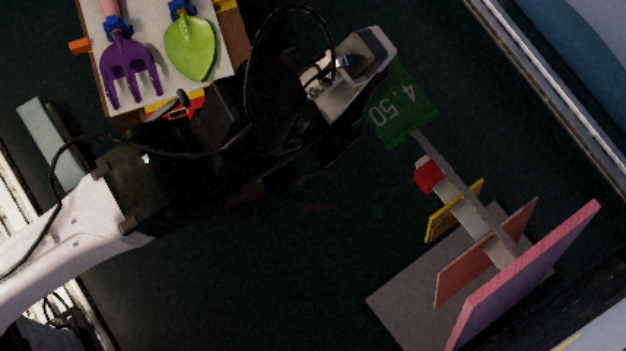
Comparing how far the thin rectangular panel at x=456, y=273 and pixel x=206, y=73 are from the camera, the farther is pixel x=206, y=73.
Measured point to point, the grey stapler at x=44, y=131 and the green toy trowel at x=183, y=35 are 238 millimetres apart.
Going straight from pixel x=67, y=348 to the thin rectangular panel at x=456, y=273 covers 434 millimetres.
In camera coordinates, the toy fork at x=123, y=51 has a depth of 1199 millimetres.
